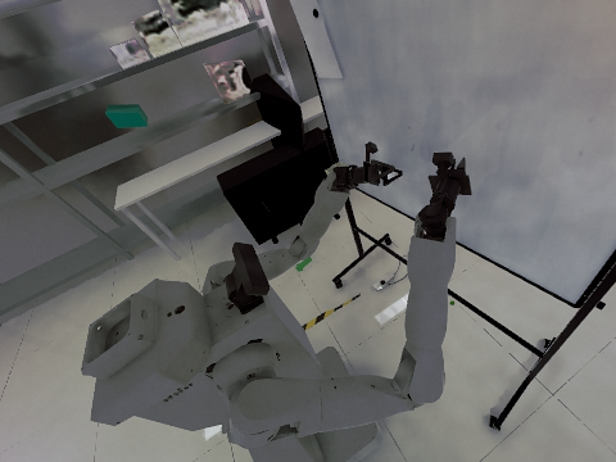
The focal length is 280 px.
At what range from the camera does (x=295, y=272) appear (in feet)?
7.823

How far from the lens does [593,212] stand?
58.0 cm

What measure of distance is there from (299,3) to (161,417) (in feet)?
4.489

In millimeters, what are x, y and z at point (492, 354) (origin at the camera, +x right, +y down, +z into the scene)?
(1073, 713, 1457)

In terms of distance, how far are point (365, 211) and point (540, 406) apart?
6.086ft

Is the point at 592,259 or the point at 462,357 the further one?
the point at 462,357

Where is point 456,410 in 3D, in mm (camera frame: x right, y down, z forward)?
(793, 943, 1361)

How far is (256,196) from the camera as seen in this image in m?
2.451

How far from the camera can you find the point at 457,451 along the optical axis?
1257 mm

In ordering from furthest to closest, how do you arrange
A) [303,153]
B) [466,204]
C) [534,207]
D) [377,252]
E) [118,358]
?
[303,153] > [377,252] > [466,204] > [534,207] > [118,358]

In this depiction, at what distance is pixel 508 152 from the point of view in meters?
0.677

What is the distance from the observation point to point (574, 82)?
0.484 m

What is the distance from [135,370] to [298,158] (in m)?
2.013

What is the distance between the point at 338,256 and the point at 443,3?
189.2cm

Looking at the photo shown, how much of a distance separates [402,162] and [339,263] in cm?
133.7

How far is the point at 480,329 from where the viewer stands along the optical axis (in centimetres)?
156.7

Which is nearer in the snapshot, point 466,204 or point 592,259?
point 592,259

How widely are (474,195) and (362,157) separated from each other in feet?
1.887

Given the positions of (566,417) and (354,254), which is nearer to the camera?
(566,417)

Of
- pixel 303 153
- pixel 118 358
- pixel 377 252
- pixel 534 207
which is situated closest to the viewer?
pixel 118 358

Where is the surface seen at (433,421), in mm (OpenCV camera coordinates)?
(667, 996, 1369)

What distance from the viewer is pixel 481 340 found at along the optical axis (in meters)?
1.524

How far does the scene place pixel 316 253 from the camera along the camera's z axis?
2.456 m
